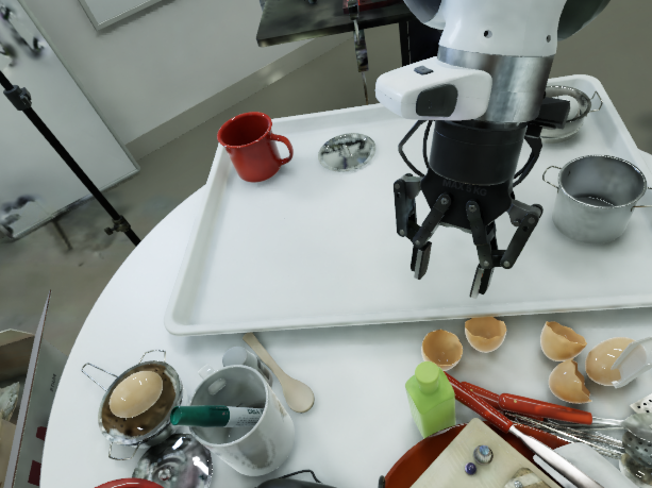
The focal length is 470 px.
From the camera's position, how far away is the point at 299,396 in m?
0.53

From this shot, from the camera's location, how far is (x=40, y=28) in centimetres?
174.3

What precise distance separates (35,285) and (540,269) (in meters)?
1.90

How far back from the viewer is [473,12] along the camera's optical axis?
1.090ft

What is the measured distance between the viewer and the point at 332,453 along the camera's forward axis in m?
0.49

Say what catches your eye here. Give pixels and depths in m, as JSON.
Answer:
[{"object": "pot lid", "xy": [346, 152], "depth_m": 0.801}, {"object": "steel pot", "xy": [599, 194], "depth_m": 0.625}, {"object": "red handled utensil", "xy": [573, 477], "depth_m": 0.400}, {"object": "eggshell", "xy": [435, 347], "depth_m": 0.532}]

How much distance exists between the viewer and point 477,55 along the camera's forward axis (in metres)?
0.34

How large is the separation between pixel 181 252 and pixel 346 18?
0.52 meters

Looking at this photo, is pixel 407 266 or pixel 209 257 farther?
pixel 209 257

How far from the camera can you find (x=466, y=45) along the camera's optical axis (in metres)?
0.34

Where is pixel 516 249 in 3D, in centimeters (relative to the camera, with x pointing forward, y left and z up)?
(40.9, -16.9, -0.5)

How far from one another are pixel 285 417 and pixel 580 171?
48.3 cm

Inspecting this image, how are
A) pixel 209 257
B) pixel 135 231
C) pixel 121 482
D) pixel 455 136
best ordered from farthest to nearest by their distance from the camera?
1. pixel 135 231
2. pixel 209 257
3. pixel 121 482
4. pixel 455 136

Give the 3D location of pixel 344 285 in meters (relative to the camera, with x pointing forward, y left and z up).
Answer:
(0.623, -0.024, -0.056)

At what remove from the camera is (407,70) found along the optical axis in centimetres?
37.5

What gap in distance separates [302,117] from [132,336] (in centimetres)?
47.1

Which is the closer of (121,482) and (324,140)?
(121,482)

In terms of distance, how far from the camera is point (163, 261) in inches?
28.84
